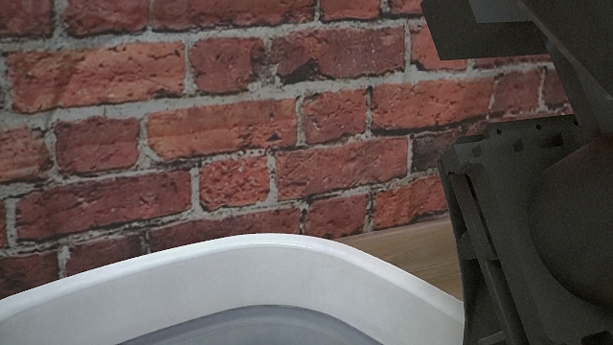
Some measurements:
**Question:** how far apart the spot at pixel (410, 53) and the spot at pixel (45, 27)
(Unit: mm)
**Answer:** About 440 mm

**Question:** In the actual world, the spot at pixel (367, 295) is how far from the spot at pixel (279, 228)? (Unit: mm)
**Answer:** About 482 mm

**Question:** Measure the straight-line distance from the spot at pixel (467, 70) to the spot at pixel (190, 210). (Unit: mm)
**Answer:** About 408 mm

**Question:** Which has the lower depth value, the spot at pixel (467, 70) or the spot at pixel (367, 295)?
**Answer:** The spot at pixel (367, 295)

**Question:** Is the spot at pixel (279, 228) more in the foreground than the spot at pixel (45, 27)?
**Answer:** Nope

